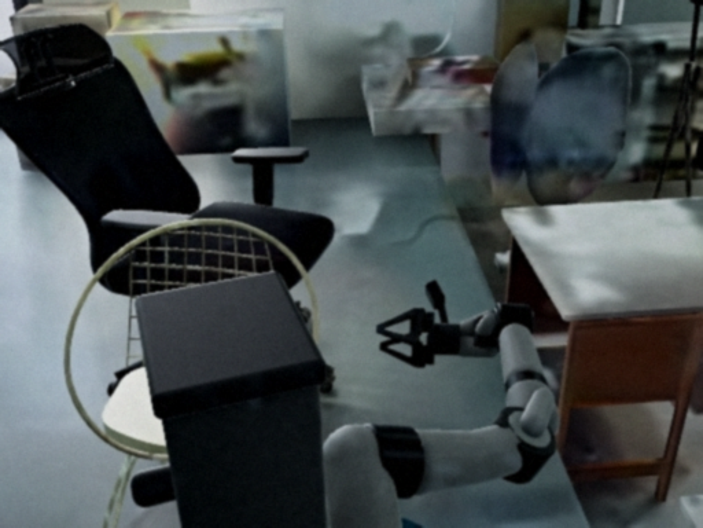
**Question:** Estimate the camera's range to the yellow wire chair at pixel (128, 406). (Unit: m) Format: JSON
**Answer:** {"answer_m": 1.67}

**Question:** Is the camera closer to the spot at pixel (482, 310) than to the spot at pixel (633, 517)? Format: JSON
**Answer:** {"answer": false}

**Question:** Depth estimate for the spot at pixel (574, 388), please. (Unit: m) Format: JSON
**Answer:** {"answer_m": 2.16}

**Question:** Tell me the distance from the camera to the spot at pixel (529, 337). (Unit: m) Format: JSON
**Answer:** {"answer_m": 1.24}

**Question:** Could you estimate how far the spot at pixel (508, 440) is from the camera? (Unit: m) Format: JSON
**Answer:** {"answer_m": 1.02}

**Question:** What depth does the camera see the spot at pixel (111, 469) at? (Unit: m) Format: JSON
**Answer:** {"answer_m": 2.14}

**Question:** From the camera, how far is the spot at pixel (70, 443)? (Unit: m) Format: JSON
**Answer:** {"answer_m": 2.23}

